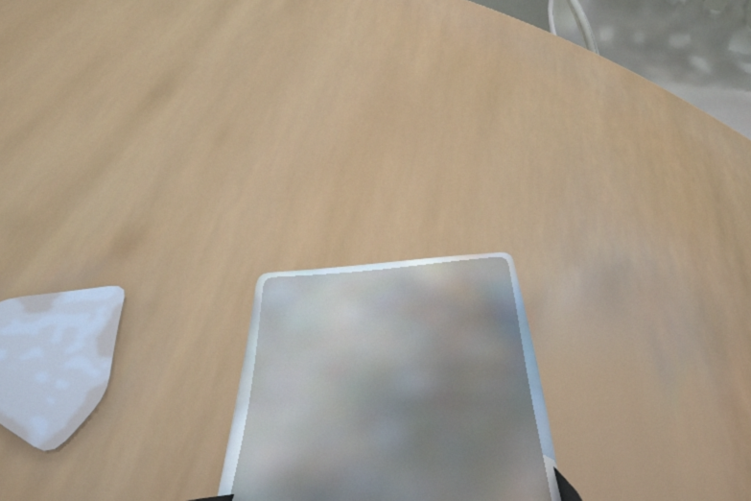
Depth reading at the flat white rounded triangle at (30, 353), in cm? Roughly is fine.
25 cm
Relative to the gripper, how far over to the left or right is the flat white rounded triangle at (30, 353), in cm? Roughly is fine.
left by 12 cm
